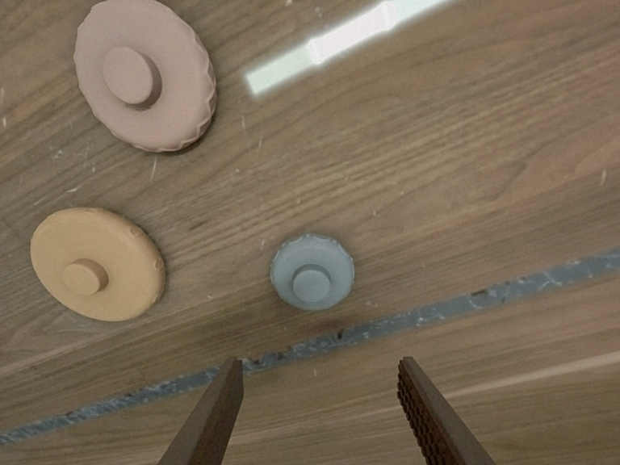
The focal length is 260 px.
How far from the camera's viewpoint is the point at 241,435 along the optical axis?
27.7cm

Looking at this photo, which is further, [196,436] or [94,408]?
[94,408]

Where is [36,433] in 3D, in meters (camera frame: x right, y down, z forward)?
(-0.308, 0.226, 0.293)

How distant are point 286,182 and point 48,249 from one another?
6.81 inches

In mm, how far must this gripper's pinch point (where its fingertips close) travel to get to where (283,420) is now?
177

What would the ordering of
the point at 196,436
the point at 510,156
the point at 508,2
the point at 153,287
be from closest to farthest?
the point at 196,436, the point at 508,2, the point at 510,156, the point at 153,287

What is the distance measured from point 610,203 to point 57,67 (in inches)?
13.98

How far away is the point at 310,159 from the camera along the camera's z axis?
0.550 feet

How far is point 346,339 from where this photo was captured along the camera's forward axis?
0.728 ft

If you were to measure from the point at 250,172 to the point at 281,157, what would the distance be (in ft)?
0.076

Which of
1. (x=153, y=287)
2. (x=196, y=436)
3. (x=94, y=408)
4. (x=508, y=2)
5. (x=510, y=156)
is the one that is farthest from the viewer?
(x=94, y=408)

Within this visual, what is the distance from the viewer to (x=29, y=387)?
0.866 ft

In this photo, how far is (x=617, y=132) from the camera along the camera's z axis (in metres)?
0.154

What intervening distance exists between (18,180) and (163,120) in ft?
0.423

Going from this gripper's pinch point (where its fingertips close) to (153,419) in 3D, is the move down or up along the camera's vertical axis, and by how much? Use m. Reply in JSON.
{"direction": "down", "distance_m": 0.127}

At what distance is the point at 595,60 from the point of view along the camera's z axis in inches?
5.56

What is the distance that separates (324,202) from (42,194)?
0.660ft

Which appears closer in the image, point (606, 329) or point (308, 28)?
point (308, 28)

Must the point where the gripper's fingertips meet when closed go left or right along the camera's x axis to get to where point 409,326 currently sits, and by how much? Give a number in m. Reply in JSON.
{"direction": "right", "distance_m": 0.077}

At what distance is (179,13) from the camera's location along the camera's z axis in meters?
0.142

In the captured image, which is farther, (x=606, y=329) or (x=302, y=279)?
(x=606, y=329)

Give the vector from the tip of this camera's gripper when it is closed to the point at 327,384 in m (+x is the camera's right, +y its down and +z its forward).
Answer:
(0.011, 0.073, 0.103)

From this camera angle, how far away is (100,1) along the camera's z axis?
14.2 centimetres

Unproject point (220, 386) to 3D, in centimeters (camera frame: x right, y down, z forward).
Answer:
(-3.7, 6.3, 10.7)

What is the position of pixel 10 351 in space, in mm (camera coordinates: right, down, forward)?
(-284, 113, 246)

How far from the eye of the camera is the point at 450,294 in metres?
0.200
